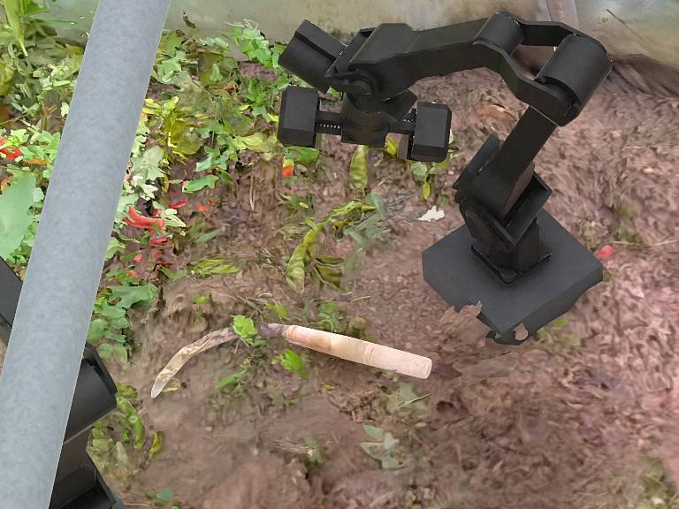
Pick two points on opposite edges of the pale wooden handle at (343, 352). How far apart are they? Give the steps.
True size: about 19.4 cm
Endpoints: (260, 330), (428, 375)
Apparent size = sqrt((428 - 260)^2 + (375 - 330)^2) = 174 px
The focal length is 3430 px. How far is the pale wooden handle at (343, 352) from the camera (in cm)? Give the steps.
Distance from the camera = focal length * true size / apparent size = 3430 * 19.4 / 174 = 382.4 cm
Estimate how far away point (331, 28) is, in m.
3.87
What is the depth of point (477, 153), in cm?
361.0
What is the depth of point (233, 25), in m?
3.88
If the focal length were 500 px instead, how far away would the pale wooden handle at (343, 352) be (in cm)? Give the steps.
Distance from the camera = focal length * true size / apparent size = 500 * 19.4 / 174 = 55.7 cm
